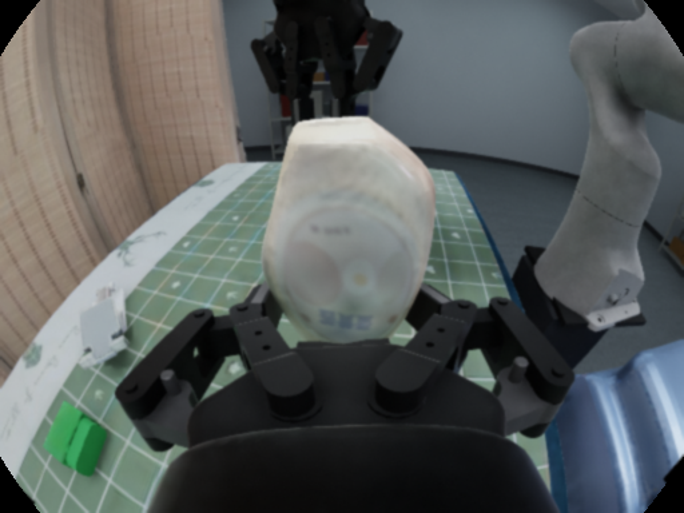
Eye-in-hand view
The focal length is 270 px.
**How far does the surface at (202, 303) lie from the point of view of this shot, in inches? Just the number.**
12.1

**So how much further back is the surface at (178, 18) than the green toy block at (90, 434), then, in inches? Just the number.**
14.2

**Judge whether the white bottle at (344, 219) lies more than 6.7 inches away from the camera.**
No

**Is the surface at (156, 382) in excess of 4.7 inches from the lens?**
No

